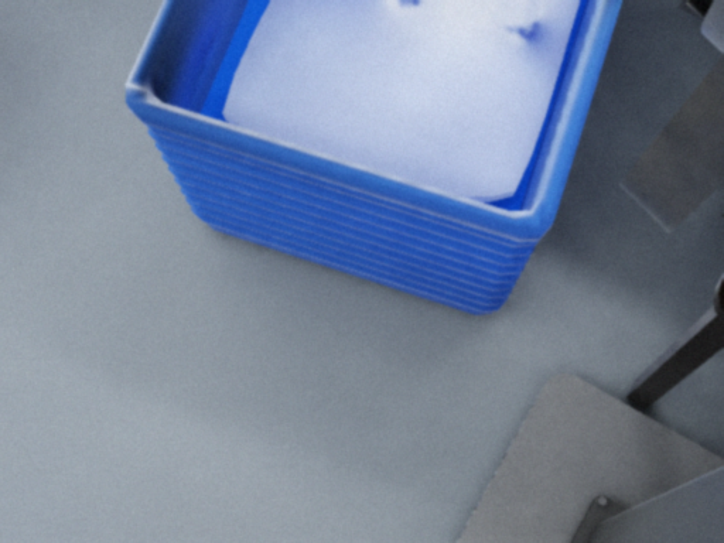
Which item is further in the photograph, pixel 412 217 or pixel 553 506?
pixel 553 506

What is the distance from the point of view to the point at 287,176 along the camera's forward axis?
1.141 m

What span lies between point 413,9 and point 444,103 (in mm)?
143

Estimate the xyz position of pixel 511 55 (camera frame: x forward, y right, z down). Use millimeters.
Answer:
(1230, 168, -243)

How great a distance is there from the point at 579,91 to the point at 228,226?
19.76 inches

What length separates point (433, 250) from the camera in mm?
1193

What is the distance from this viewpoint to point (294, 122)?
120.6 centimetres

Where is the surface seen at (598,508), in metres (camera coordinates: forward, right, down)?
(1.264, 0.274, 0.274)

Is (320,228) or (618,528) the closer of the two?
(618,528)

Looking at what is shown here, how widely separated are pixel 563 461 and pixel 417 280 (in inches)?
10.85

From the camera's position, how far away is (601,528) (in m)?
1.223

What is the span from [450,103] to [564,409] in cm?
39.7

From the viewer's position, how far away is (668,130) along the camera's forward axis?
205mm

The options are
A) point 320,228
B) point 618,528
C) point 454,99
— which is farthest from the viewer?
point 320,228

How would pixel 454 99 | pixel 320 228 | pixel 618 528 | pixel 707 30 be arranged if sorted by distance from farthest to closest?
pixel 320 228, pixel 454 99, pixel 618 528, pixel 707 30

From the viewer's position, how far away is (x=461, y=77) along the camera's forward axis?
1.212 meters

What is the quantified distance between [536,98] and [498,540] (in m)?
0.509

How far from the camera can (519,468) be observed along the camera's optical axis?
1291 mm

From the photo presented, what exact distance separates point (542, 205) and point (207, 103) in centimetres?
42.8

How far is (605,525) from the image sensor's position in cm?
120.5

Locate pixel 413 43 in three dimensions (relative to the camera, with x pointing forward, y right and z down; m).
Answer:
(1.254, 0.059, -0.262)

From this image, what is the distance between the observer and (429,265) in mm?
1257

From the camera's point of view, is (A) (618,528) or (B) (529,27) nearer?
(A) (618,528)
